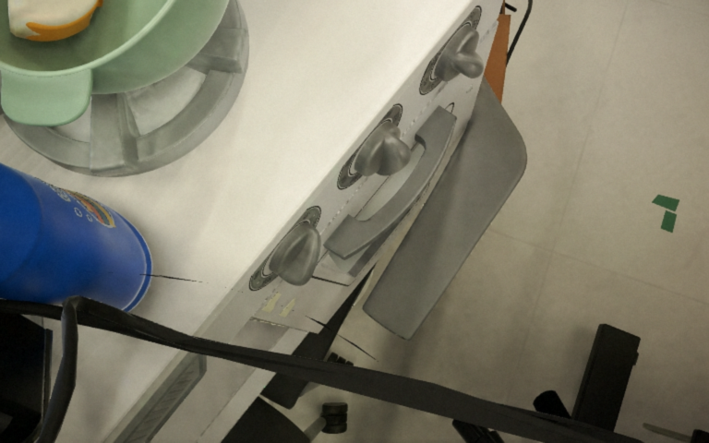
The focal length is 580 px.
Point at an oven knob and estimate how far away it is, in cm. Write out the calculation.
Position in the image: (380, 156)
Opposite edges: (363, 175), (399, 139)
Size in the image = √((399 - 363)² + (175 - 139)²) = 51 px
Real size ≈ 2.9 cm
Depth = focal length · real size / size in the image = 580 · 2.9 / 51 = 33.0 cm
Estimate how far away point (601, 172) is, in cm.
118.2
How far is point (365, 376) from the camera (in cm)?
19.5
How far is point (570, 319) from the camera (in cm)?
112.0
